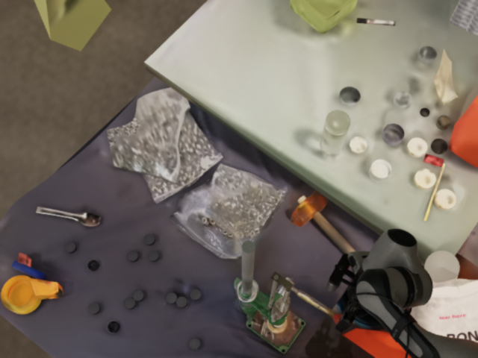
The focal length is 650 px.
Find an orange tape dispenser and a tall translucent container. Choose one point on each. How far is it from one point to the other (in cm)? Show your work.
Orange tape dispenser: at (15, 289), depth ≈ 197.2 cm
Tall translucent container: at (337, 136), depth ≈ 183.0 cm
Offset across the image ≈ 106.2 cm
Depth offset = 197.2 - 183.0 = 14.2 cm
Straight-line distance = √(offset across the image² + depth offset²) = √(106.2² + 14.2²) = 107.1 cm
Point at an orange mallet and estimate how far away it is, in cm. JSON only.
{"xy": [303, 216], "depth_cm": 200.3}
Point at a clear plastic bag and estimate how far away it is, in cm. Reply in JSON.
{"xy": [142, 152], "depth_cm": 208.6}
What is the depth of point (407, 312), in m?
1.378
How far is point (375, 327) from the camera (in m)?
2.250
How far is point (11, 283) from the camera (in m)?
1.932
